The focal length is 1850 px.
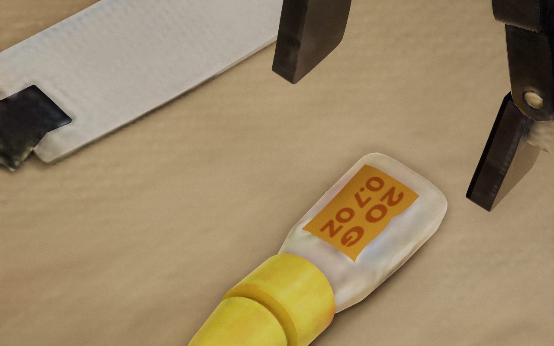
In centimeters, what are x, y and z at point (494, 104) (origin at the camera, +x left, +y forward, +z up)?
(-6.2, 53.0, 2.0)

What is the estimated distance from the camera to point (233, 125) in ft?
1.677

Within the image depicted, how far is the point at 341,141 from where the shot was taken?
513 millimetres

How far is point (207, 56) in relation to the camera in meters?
0.523

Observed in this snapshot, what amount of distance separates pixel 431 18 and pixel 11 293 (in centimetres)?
16.0

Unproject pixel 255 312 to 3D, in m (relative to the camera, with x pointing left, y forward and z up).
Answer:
(0.005, 0.442, -0.033)

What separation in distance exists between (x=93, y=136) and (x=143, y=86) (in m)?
0.024

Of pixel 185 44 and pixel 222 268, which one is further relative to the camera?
pixel 185 44

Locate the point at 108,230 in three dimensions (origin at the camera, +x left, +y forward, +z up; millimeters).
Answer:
(44, 482, -15)

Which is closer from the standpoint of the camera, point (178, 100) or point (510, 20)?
point (510, 20)

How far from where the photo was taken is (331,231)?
18.42 inches

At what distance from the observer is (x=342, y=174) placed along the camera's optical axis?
0.505 m

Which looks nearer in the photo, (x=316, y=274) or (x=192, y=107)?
(x=316, y=274)

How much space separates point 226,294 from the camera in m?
0.453

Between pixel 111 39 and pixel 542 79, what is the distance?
0.172m

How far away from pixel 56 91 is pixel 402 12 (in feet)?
0.359

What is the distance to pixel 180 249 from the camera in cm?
48.1

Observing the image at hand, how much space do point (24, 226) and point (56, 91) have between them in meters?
0.046

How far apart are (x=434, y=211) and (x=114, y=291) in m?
0.086

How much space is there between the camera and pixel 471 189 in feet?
1.392

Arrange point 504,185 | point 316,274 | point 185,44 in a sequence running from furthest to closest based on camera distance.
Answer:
1. point 185,44
2. point 316,274
3. point 504,185

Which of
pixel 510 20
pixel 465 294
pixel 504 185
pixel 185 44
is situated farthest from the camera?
pixel 185 44

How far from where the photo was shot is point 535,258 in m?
0.496
